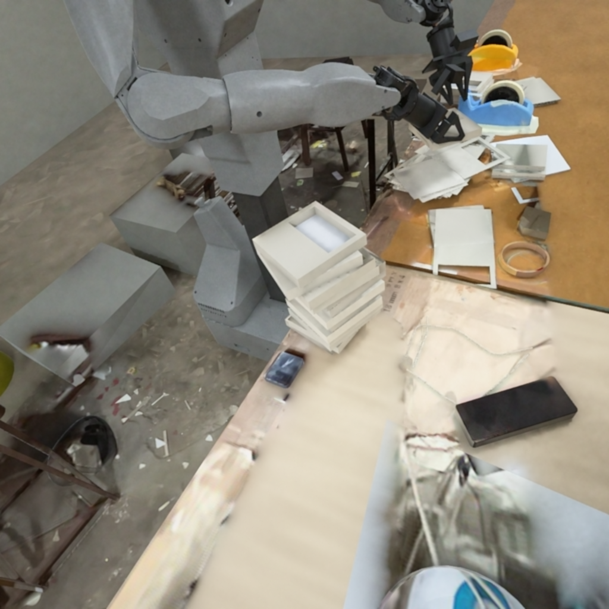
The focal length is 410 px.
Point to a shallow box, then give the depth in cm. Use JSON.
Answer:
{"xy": [303, 248], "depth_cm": 58.6}

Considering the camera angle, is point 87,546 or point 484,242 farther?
point 87,546

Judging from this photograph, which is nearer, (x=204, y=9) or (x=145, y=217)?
(x=204, y=9)

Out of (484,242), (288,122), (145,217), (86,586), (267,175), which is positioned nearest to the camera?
(288,122)

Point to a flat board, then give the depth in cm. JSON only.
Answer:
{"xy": [475, 244], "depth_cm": 87.5}

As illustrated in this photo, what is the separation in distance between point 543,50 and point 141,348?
203.4 cm

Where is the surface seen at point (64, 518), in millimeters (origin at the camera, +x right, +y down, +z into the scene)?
(-898, 800, 1547)

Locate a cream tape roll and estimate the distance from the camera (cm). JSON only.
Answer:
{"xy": [502, 89], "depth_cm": 109.9}

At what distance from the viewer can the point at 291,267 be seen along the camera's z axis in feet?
1.855

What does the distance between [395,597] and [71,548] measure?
1.426 metres

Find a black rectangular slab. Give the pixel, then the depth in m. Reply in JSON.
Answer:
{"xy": [502, 415], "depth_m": 0.607}

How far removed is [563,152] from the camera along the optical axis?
1.041 meters

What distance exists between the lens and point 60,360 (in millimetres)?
1812

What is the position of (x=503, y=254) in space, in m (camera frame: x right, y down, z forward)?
(0.414, -0.105, 0.860)

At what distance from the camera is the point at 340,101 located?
2.537ft

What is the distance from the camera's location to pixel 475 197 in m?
0.992

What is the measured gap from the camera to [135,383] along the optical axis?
74.46 inches

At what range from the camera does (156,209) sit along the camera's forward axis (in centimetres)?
223.3

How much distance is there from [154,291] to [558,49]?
194.8 centimetres

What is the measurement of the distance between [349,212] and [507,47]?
119.4cm

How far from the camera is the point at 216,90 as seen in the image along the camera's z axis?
2.347 ft
